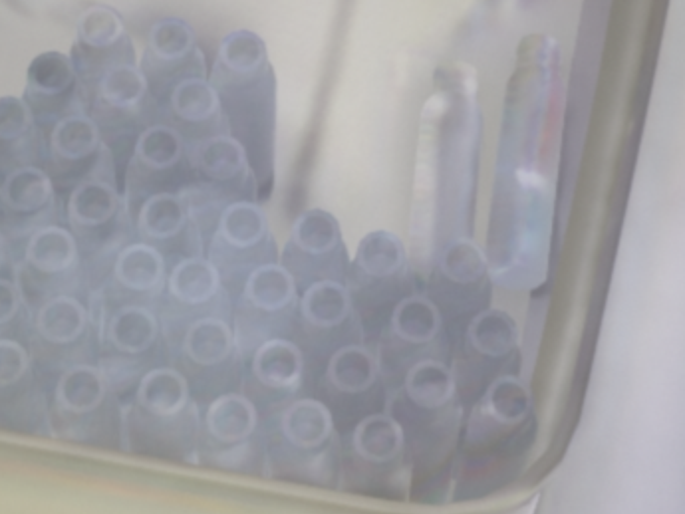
Operator: Quick one: depth of the surface at x=564, y=451?
Robot: Approximately 629 millimeters.
Operator: Find the distance between the surface at x=22, y=314 and the camera.
Robot: Approximately 658 millimeters.
Operator: Depth estimate for the surface at x=280, y=360, please.
Robot: Approximately 655 millimeters.
Operator: As seen in the photo, which lies farther from the camera: the surface at x=578, y=358 or the surface at x=330, y=139?
Robot: The surface at x=330, y=139.
Operator: What's the z-distance of the surface at x=137, y=191 from the camera?
Robot: Approximately 678 millimeters.
Operator: Need depth of the surface at x=100, y=304 from the camera.
Robot: Approximately 689 millimeters.
